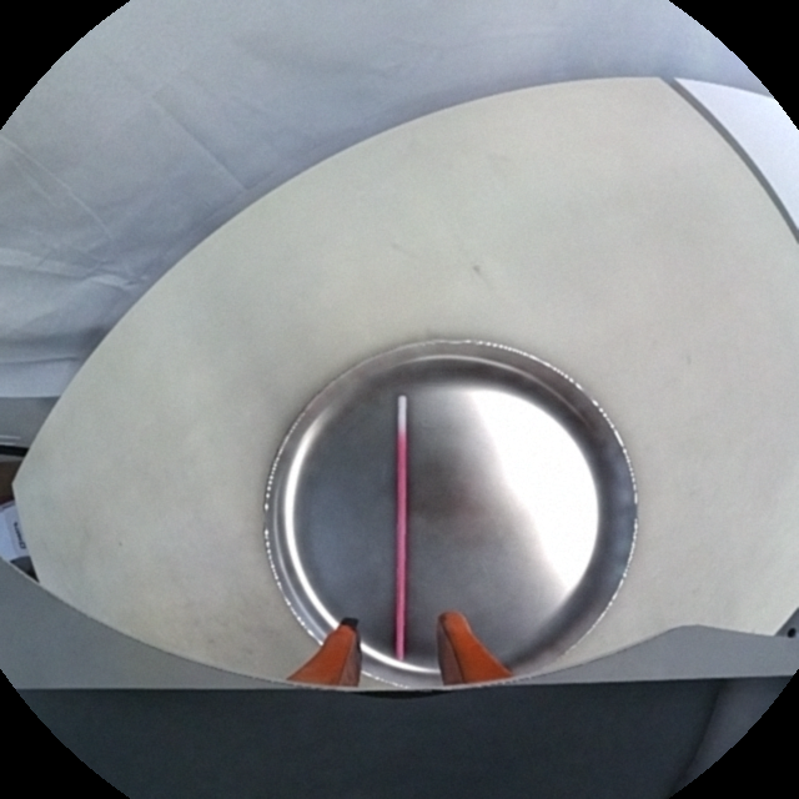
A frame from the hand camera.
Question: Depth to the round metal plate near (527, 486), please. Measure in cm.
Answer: Looks like 20.1 centimeters.

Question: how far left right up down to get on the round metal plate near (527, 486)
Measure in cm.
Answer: Slide 8.3 centimeters right and 3.4 centimeters up.

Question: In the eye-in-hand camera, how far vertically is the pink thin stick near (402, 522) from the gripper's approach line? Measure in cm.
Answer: Moving 1.0 centimeters up aligns it.

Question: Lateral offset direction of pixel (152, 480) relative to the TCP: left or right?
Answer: I'm going with left.

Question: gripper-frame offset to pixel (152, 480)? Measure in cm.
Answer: The TCP reaches pixel (152, 480) after a tool-frame translation of 23.9 centimeters left, 1.0 centimeters up and 14.3 centimeters forward.

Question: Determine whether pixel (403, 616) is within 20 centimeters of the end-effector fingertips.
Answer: Yes.

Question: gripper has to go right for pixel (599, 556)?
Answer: Yes.

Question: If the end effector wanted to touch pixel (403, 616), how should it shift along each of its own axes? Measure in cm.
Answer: It's 0.3 centimeters right, 6.7 centimeters down and 9.3 centimeters forward.

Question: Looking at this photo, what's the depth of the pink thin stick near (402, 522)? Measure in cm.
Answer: Maybe 20.6 centimeters.

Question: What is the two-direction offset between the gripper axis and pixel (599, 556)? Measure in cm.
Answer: In gripper coordinates, pointing the fingers straight at pixel (599, 556) calls for a shift of 14.1 centimeters right and 1.9 centimeters down.

